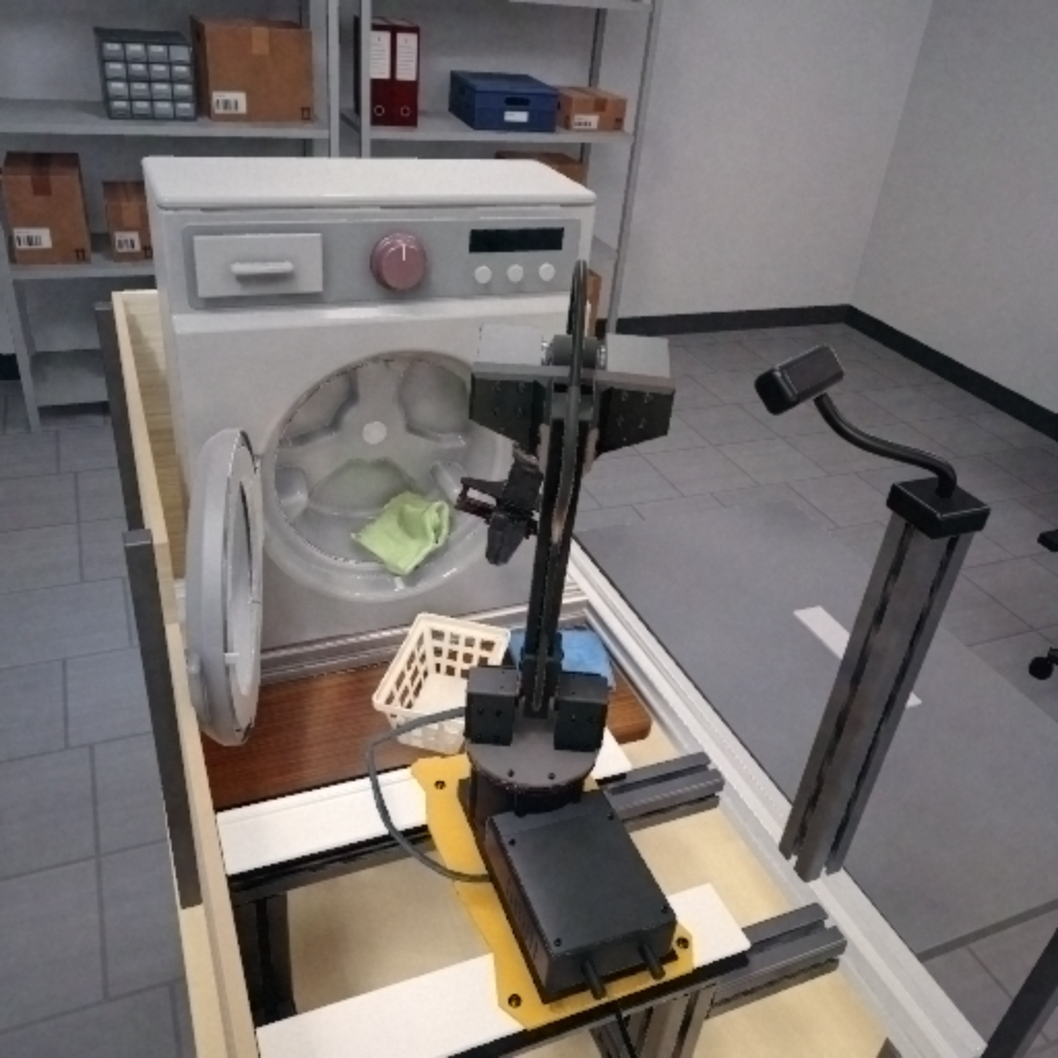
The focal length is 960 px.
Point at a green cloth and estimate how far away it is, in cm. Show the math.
Position in the image: (385, 540)
Edge pixels: (378, 555), (438, 502)
Span in pixels = sqrt((438 - 378)^2 + (555 - 502)^2) = 80 px
Real span: about 8.4 cm
Distance from the camera = focal length * real span / span in pixels = 960 * 8.4 / 80 = 100.8 cm
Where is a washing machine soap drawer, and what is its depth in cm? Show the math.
Position in the image: (226, 259)
Edge pixels: (196, 267), (322, 263)
Span in pixels = sqrt((322 - 196)^2 + (267 - 263)^2) = 126 px
Real span: about 9.9 cm
Distance from the camera = focal length * real span / span in pixels = 960 * 9.9 / 126 = 75.4 cm
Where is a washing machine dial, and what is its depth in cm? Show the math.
Position in the image: (401, 253)
Edge pixels: (397, 234), (397, 291)
Span in pixels = 291 - 234 = 57 px
Real span: about 4.7 cm
Distance from the camera = focal length * real span / span in pixels = 960 * 4.7 / 57 = 79.2 cm
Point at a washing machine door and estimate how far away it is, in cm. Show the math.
Position in the image: (226, 631)
Edge pixels: (225, 429), (225, 745)
Span in pixels = 745 - 429 = 316 px
Real span: about 23.2 cm
Distance from the camera = focal length * real span / span in pixels = 960 * 23.2 / 316 = 70.5 cm
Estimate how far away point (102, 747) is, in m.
2.032
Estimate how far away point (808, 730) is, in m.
1.189
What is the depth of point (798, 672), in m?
1.283
